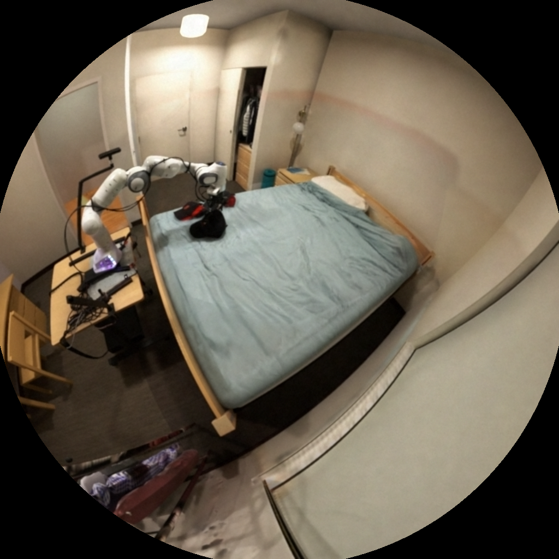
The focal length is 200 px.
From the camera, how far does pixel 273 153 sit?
94.12 inches

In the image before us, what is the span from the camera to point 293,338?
3.236ft

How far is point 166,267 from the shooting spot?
3.419 ft

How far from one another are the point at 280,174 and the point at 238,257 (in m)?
1.690

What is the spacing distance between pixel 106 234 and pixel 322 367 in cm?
196.2

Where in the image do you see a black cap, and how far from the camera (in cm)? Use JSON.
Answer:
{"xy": [201, 230], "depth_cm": 124.5}

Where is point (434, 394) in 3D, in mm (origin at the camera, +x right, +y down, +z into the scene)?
(618, 459, 519)

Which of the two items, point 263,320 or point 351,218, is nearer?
point 263,320

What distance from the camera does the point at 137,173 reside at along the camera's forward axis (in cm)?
65.9

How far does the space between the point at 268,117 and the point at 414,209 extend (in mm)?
2010

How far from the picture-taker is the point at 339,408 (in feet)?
3.347

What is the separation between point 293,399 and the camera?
4.875 ft

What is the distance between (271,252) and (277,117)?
197.0 cm

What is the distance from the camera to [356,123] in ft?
5.437

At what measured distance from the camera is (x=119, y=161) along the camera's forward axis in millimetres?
1442

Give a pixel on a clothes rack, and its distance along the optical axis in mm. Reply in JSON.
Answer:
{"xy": [177, 468], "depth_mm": 456}

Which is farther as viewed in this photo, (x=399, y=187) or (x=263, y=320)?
(x=399, y=187)

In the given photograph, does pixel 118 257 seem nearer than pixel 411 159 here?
Yes

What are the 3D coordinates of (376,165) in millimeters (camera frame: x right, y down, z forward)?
(1073, -1266, 1755)
